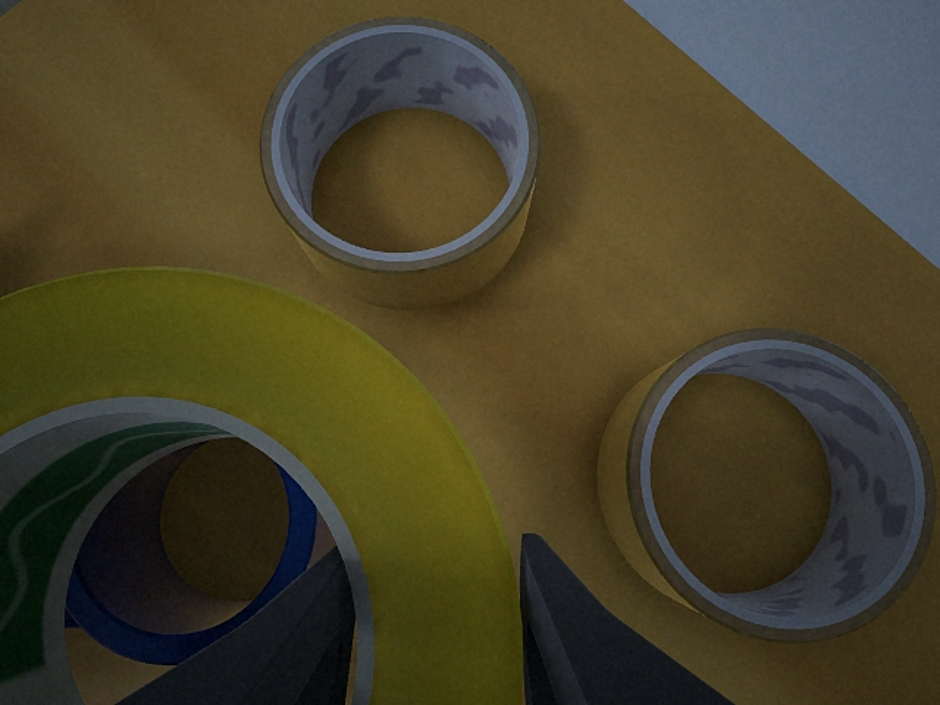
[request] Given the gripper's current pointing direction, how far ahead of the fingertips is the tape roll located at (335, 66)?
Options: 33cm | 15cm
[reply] 15cm
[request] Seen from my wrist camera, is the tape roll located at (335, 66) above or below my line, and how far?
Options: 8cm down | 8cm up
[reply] 8cm up
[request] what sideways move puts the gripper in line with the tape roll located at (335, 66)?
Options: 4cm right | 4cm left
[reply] 4cm left
